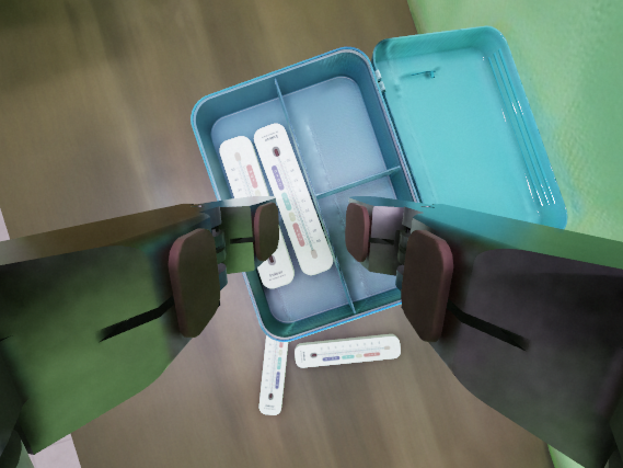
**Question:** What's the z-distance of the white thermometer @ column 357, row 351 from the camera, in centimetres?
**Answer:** 31.1 cm

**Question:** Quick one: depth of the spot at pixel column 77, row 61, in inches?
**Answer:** 12.8 in

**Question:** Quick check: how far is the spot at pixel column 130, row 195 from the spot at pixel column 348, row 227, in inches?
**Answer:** 13.3 in

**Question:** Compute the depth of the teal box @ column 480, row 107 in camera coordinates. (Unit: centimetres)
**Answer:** 25.2 cm

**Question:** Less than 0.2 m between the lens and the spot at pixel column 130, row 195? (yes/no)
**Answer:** no

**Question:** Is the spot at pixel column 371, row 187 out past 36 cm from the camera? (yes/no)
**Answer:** no

